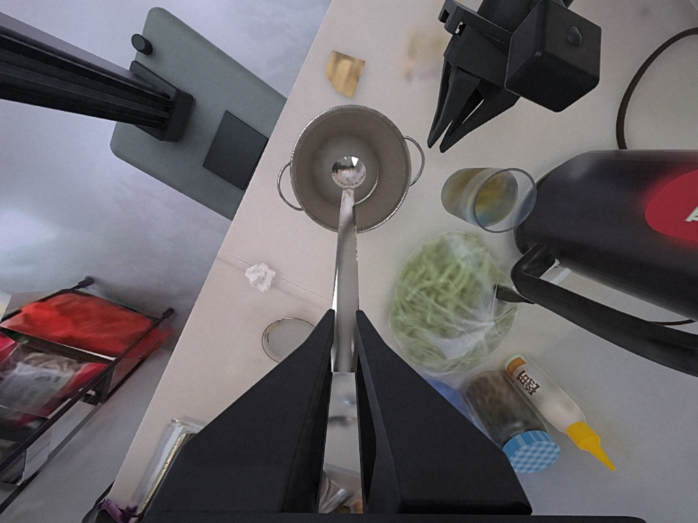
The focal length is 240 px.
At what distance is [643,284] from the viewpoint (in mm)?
221

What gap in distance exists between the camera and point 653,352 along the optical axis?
0.183 metres

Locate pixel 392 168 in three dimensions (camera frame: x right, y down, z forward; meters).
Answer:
(0.053, -0.112, 0.290)

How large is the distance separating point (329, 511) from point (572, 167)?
88.8cm

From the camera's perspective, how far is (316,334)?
0.268 feet

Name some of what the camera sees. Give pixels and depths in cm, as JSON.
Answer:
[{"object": "silver metal pot", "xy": [377, 201], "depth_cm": 31.1}, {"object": "spice jar", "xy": [494, 395], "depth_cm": 41.9}, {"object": "white sauce bottle", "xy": [553, 398], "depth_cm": 37.3}, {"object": "silver metal spoon", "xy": [346, 266], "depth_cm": 11.8}, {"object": "glass cup", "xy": [479, 200], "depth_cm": 28.0}, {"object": "black electric kettle", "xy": [638, 236], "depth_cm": 21.4}]

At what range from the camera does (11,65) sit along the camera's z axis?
36.1 cm

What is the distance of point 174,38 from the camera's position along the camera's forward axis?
0.696 m

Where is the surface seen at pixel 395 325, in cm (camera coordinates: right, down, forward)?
(7.5, 10.4, 39.4)

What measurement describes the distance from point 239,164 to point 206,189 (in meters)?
0.156

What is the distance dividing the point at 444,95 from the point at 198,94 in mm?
836

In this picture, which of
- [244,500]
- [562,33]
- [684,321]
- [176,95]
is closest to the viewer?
[244,500]

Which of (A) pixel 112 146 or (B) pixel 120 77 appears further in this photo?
(A) pixel 112 146

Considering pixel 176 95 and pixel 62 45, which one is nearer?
pixel 62 45

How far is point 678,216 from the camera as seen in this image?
19.1 centimetres

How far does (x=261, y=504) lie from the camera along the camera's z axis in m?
0.032

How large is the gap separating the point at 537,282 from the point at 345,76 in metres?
0.314

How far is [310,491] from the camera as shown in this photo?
0.186 ft
